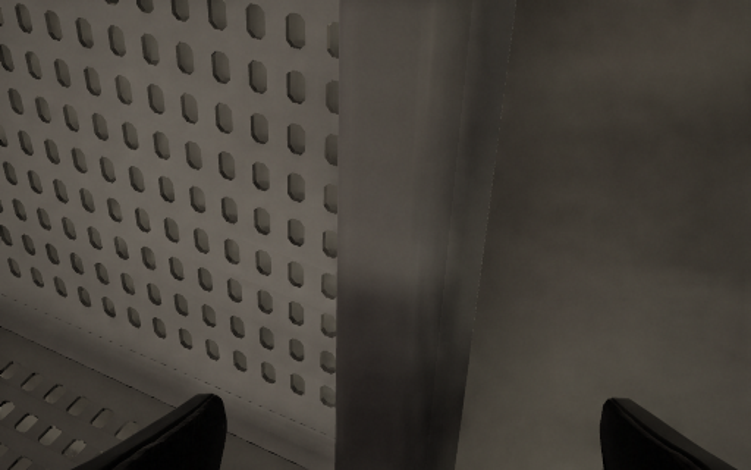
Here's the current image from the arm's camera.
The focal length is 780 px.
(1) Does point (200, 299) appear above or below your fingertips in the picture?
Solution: above
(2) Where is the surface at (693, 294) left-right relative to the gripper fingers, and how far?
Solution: right: 64 millimetres
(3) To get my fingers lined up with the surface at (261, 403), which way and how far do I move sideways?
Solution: left: 48 millimetres
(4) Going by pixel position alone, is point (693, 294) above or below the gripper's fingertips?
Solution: above
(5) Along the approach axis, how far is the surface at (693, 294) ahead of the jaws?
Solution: 36 millimetres
